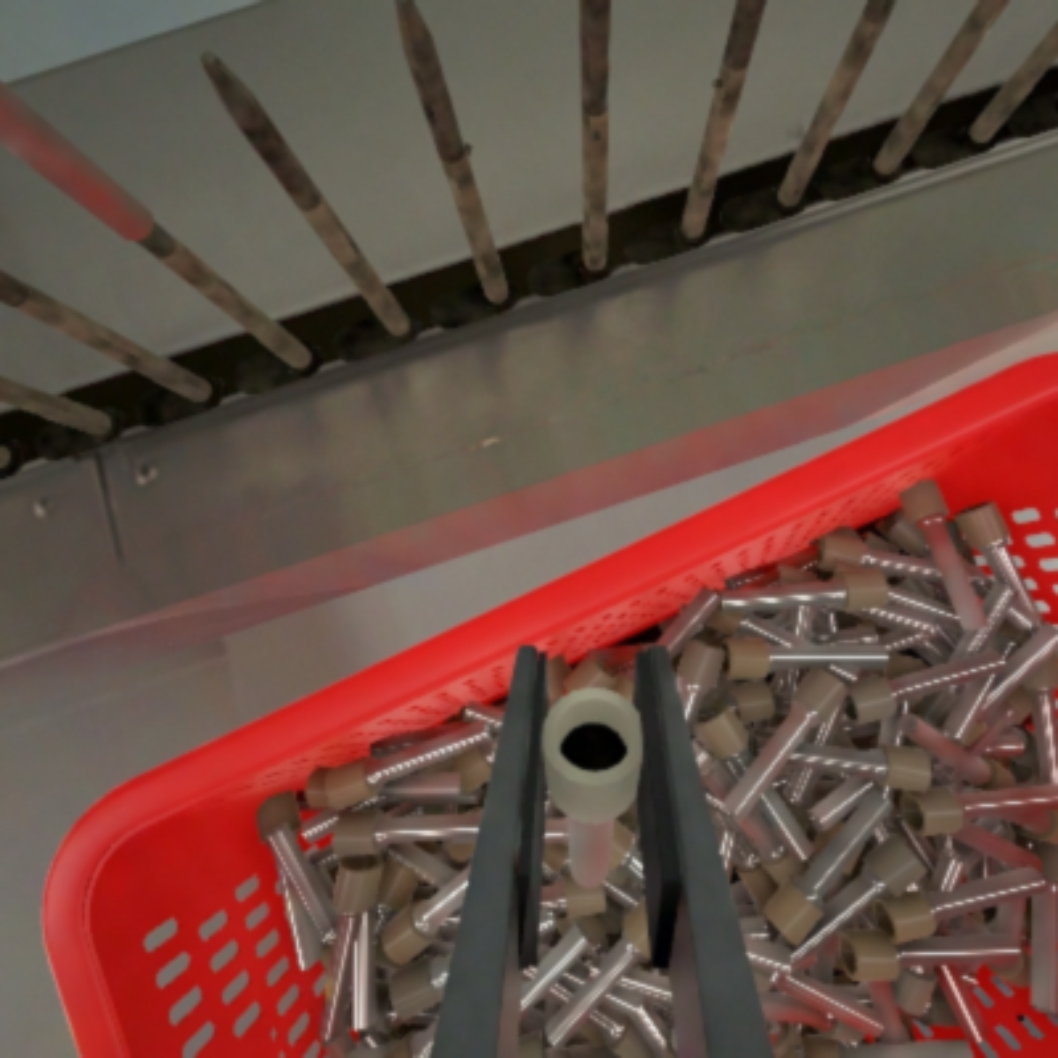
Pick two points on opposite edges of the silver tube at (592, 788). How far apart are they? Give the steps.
Physical size ≈ 1.9 cm
Endpoints: (548, 788), (637, 788)
Apparent size = 637 - 548 = 89 px
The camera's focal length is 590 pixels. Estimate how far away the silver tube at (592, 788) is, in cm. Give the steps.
Distance from the camera = focal length · physical size / apparent size = 590 · 1.9 / 89 = 12.6 cm
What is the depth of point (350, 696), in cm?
25.0
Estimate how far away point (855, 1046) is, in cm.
32.4
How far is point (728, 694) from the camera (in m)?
0.331
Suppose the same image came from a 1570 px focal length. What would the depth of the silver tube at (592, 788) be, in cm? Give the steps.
Distance from the camera = focal length · physical size / apparent size = 1570 · 1.9 / 89 = 33.5 cm
